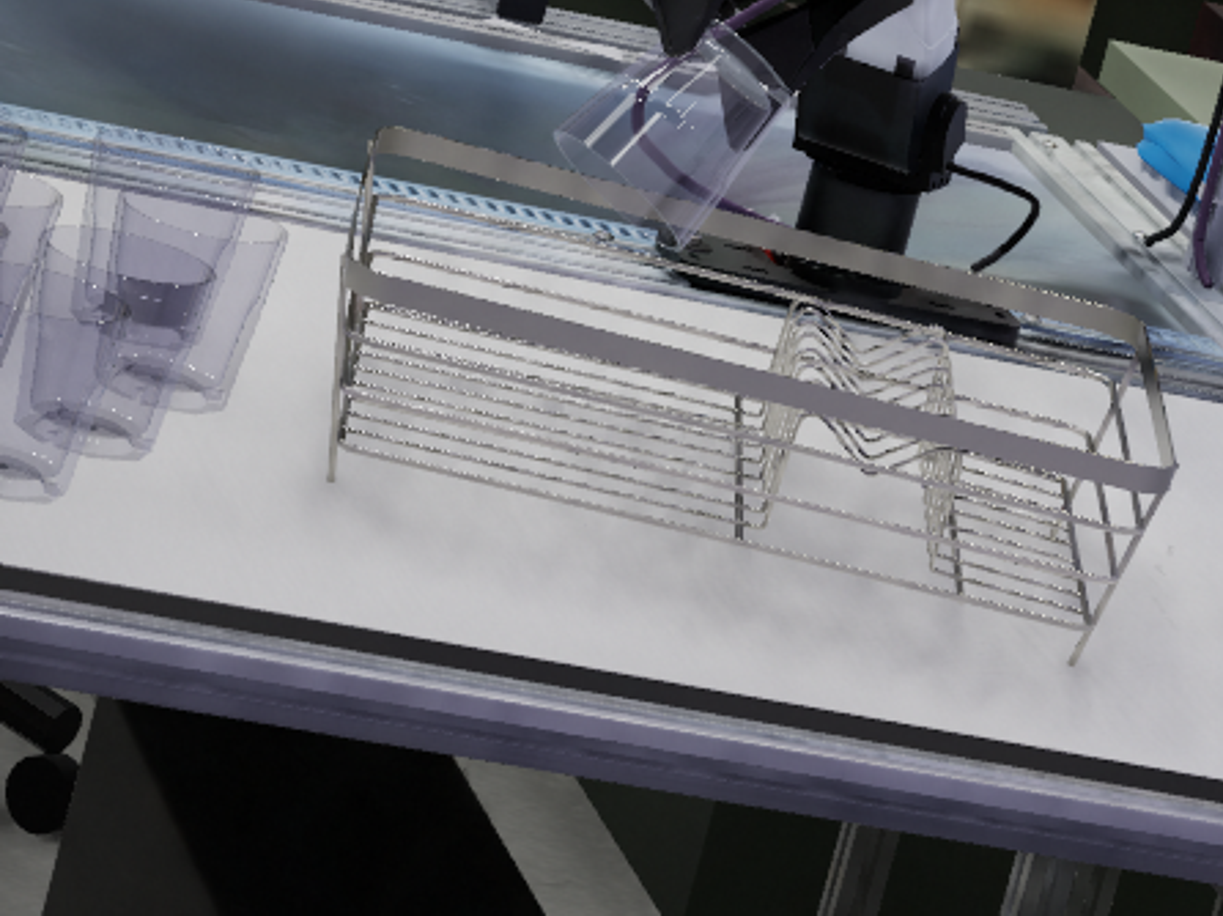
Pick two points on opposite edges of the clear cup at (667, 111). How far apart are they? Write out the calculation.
Real size: about 7.4 cm
Endpoints: (625, 69), (734, 179)
Size in pixels = sqrt((734 - 625)^2 + (179 - 69)^2) = 155 px
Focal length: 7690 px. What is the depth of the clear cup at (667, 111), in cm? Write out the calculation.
Distance = focal length * real size / size in pixels = 7690 * 7.4 / 155 = 367.1 cm
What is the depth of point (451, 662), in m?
3.417
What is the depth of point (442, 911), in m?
4.132
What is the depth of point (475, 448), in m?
3.743
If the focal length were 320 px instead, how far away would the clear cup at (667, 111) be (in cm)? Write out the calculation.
Distance = focal length * real size / size in pixels = 320 * 7.4 / 155 = 15.3 cm
